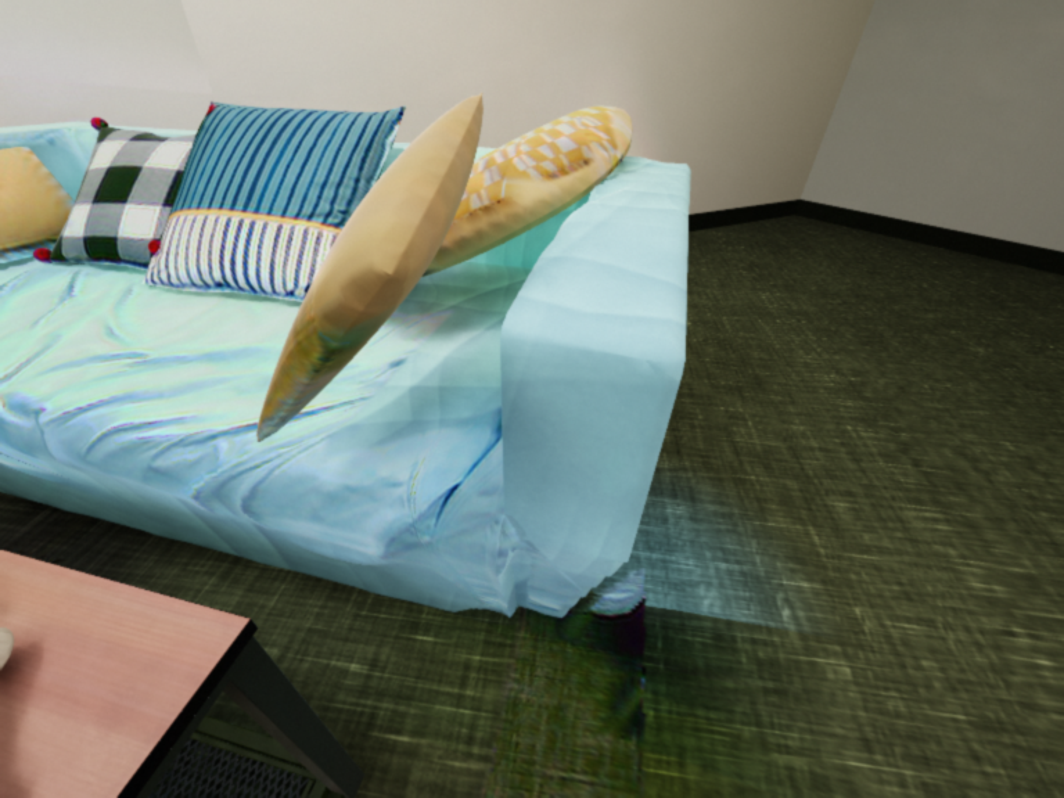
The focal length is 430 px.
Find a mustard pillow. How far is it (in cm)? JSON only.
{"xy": [342, 305], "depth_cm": 28.7}
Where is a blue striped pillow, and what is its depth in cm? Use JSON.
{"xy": [250, 233], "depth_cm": 82.4}
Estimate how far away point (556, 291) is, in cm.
37.7
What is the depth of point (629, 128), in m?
0.905
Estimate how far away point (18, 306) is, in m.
0.821
